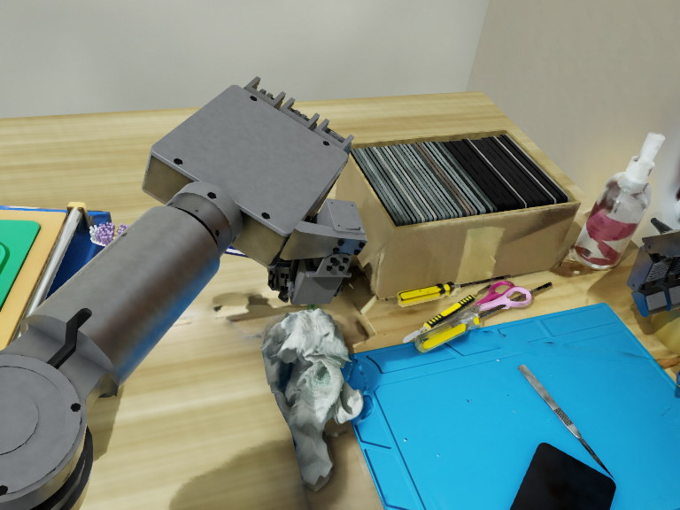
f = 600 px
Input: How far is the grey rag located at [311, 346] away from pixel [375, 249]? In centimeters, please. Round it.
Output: 15 cm
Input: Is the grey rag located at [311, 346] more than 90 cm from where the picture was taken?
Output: No
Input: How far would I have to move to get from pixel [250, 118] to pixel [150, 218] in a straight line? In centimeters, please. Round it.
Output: 12 cm
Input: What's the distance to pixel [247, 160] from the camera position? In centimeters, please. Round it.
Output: 37 cm
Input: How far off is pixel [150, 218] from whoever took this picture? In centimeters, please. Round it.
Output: 30 cm
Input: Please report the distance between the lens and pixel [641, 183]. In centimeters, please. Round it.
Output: 69 cm
